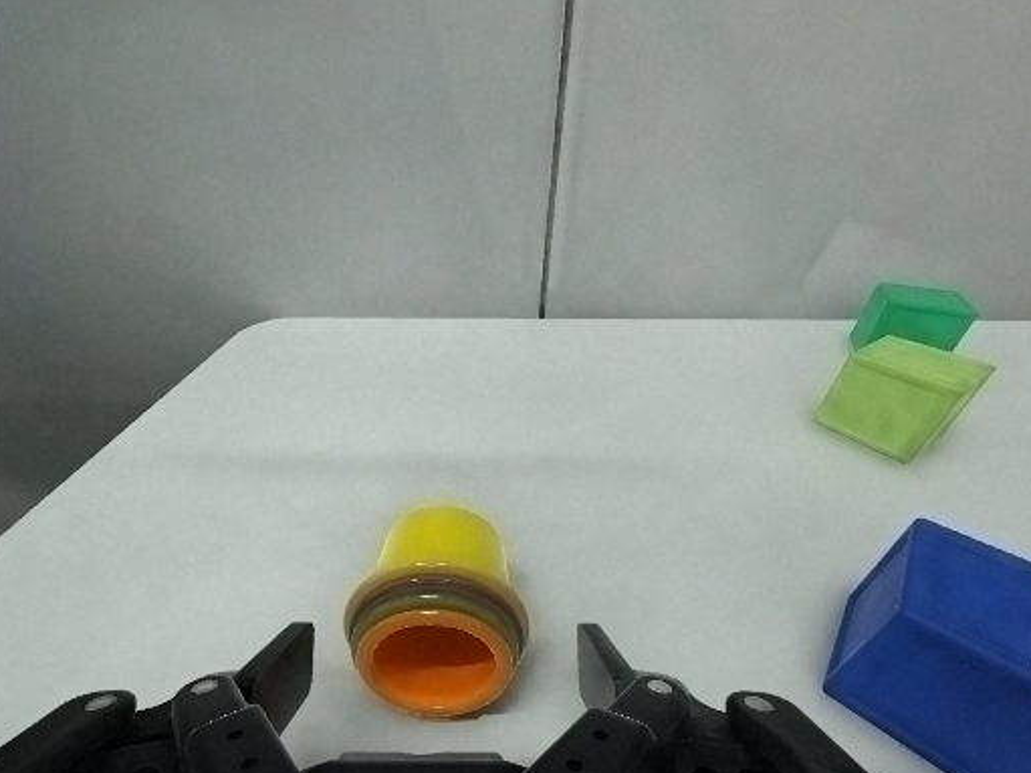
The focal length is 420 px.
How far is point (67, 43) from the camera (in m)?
0.34
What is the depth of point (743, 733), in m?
0.08
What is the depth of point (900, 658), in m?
0.13
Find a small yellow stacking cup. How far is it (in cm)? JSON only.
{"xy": [438, 551], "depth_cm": 14.3}
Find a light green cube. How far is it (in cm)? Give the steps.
Location: (906, 386)
Edges: (877, 451), (926, 345)
Apparent size = √((926 - 877)² + (451 - 345)²) = 117 px
Physical size ≈ 7.5 cm
Distance = focal length · physical size / apparent size = 420 · 7.5 / 117 = 26.9 cm
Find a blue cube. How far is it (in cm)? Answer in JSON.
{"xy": [999, 701], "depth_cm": 11.9}
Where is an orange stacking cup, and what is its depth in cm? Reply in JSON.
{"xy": [442, 652], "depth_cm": 16.1}
